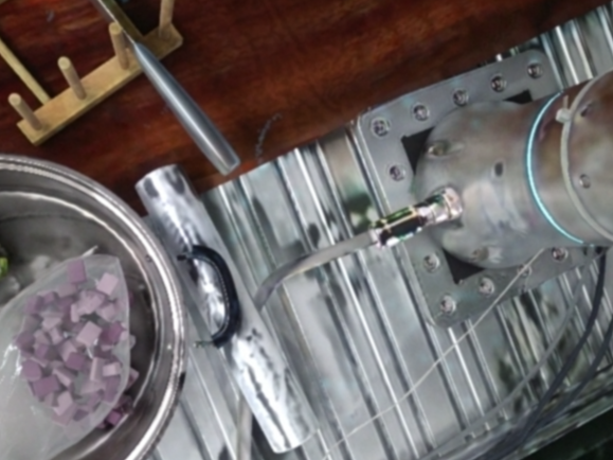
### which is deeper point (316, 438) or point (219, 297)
Point (316, 438).

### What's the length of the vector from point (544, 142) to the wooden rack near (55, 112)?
About 38.6 centimetres.

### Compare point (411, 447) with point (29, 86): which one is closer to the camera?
Point (29, 86).

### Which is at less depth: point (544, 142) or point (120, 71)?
Point (544, 142).

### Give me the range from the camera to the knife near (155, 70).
About 44.9 centimetres.

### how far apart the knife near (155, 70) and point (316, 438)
About 35.6 centimetres.

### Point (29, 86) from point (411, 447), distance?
About 47.8 centimetres.

